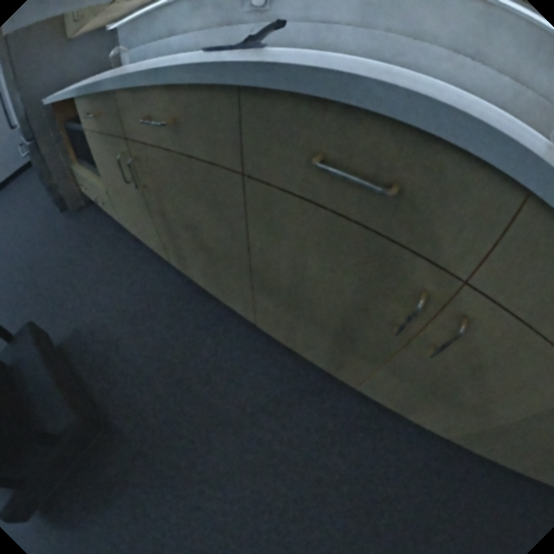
Operator: Is the blue-grey flat pan @ (x=250, y=41) nearer to the camera than the door @ (x=119, y=184), or the other way round?
Robot: The blue-grey flat pan.
Operator: Is the spot at pixel (x=506, y=325) nearer to the camera than the drawer @ (x=104, y=199), or the other way round?
Robot: The spot at pixel (x=506, y=325).
Operator: Is the spot at pixel (x=364, y=115) nearer to the camera than the spot at pixel (x=194, y=370), or the other way round?
Robot: The spot at pixel (x=364, y=115).
Operator: Is the spot at pixel (x=393, y=536) nearer to the camera than the spot at pixel (x=193, y=102), or the other way round?
Robot: The spot at pixel (x=193, y=102).
Operator: Would you say the spot at pixel (x=256, y=441) lies more than 360 millimeters from where the camera is?
Robot: Yes.
Operator: How far does the spot at pixel (x=228, y=277) lie from the point of view of this shot?
Robot: 720 millimeters.
